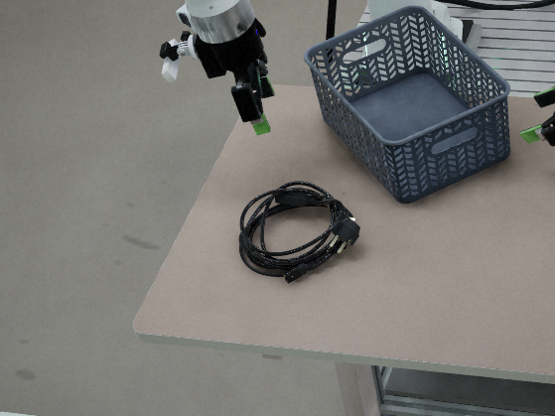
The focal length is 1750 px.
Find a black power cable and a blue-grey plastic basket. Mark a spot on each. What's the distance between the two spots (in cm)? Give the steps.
Black power cable: at (339, 229), depth ≈ 255.8 cm
Blue-grey plastic basket: at (452, 146), depth ≈ 274.0 cm
Difference in the image plane ≈ 21.9 cm
Depth difference = 274.0 - 255.8 = 18.2 cm
Distance = sqrt(difference in the image plane^2 + depth difference^2) = sqrt(21.9^2 + 18.2^2) = 28.5 cm
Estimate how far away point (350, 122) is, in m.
2.830
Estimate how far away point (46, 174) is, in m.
4.365
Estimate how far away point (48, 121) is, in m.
4.539
